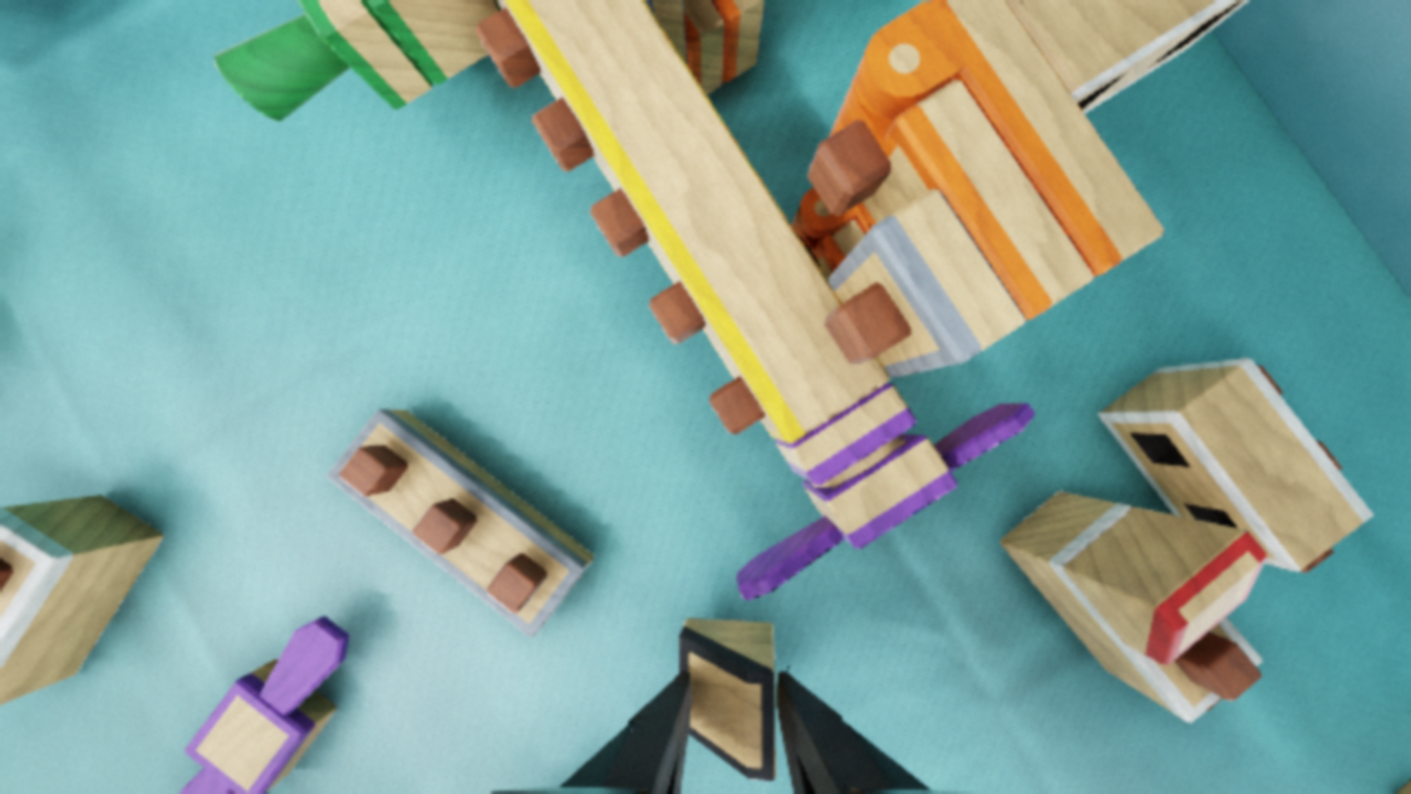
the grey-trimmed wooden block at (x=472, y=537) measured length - 0.095 m.
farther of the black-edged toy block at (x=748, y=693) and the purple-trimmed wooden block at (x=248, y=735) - The purple-trimmed wooden block.
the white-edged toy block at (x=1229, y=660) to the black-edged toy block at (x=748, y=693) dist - 0.141 m.
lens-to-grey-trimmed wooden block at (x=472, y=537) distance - 0.166 m.
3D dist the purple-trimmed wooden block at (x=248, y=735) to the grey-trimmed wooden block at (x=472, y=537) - 0.104 m.
